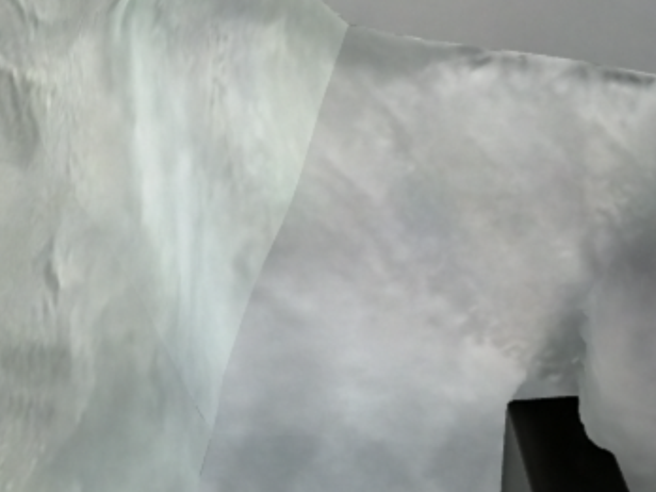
Q1. What is the depth value of the point at x=579, y=468 (cm)? Answer in JSON.
A1. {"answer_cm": 15.5}

Q2. Work out how far the point at x=80, y=410 is from the camera's viewpoint. (in cm) Answer in JSON.
A2. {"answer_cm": 17.9}

Q3. Ranking the point at x=51, y=21 and the point at x=262, y=489 by distance from the camera, which comes out farther? Answer in JSON.
A3. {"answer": "point at x=51, y=21"}

Q4. Could you estimate how far the point at x=330, y=85 is from the camera (cm)? Answer in JSON.
A4. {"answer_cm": 14.8}

